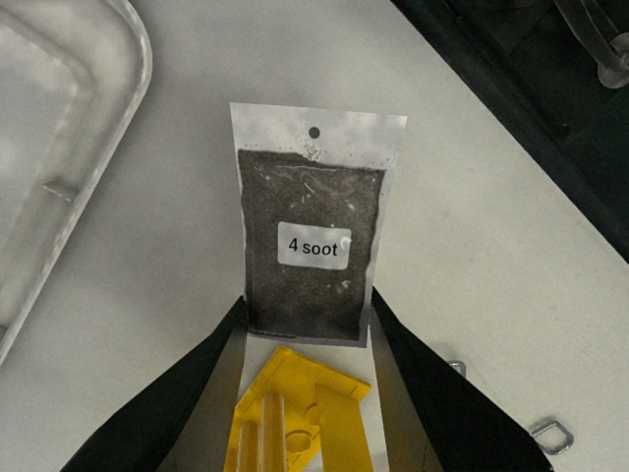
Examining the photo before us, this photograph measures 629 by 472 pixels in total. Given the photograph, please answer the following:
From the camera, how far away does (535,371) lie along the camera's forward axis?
271 millimetres

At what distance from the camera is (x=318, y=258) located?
11.8cm

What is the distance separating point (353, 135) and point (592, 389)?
0.333m

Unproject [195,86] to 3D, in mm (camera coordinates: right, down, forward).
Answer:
(-59, -74, 168)

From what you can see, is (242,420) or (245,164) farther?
(242,420)

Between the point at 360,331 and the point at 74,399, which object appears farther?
the point at 74,399

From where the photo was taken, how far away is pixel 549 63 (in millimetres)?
166

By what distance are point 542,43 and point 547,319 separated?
18.9cm

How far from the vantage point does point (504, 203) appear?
212 millimetres

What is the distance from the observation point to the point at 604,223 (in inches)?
8.82

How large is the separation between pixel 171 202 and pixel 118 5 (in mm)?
90

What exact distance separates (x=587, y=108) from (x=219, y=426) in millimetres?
223

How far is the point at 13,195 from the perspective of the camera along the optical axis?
0.547 ft

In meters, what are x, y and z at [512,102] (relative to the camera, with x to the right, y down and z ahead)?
(0.110, -0.074, 0.187)

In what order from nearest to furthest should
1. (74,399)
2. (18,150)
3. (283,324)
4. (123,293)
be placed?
(283,324)
(18,150)
(123,293)
(74,399)

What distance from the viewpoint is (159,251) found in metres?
0.198

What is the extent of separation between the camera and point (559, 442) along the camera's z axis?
310 mm
